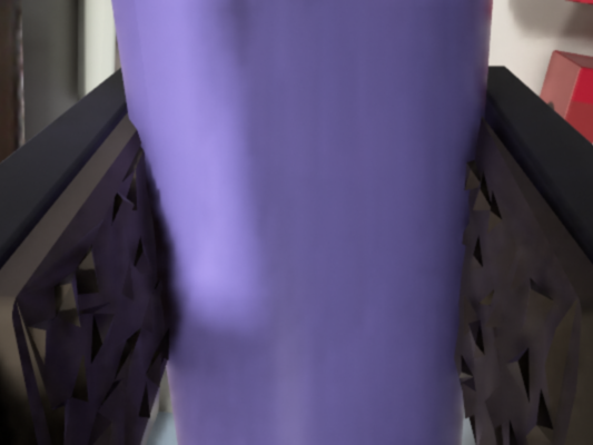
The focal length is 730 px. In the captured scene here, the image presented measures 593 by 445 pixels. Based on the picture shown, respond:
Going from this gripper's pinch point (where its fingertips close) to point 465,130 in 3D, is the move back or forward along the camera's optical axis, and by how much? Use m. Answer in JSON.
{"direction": "back", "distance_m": 0.023}

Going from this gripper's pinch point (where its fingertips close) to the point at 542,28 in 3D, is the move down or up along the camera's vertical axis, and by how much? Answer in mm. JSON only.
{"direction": "up", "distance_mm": 81}

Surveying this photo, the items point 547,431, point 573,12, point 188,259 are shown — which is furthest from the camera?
point 573,12

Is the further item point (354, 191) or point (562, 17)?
point (562, 17)

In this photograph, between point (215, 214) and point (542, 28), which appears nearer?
point (215, 214)

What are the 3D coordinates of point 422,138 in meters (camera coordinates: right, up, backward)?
(0.010, 0.006, -0.056)

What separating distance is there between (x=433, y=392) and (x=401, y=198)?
0.071ft

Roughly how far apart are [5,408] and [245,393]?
28 millimetres

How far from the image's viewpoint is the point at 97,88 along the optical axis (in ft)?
0.23

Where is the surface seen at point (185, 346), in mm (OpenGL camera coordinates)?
(-10, -11, -67)

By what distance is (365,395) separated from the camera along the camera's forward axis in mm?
64

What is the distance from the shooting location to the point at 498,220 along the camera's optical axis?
52 millimetres

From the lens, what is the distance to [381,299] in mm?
60

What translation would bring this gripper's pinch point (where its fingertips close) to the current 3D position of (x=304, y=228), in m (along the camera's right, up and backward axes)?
(-0.001, -0.005, 0.026)

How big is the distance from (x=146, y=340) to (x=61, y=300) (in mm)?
22

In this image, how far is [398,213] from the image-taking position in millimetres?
57

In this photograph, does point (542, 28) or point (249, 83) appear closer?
point (249, 83)

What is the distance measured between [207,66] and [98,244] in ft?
0.05

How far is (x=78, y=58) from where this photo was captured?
0.752ft

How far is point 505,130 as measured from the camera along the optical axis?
6.0 cm

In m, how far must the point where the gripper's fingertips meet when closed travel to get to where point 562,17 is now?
0.27

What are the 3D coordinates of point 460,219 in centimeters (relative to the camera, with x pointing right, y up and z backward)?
(1.4, 0.0, -6.3)

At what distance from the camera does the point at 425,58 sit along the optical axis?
0.05 meters

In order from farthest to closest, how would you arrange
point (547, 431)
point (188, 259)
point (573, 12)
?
point (573, 12) > point (188, 259) > point (547, 431)

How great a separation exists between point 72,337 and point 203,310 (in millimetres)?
19

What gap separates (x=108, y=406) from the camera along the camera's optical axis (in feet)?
0.17
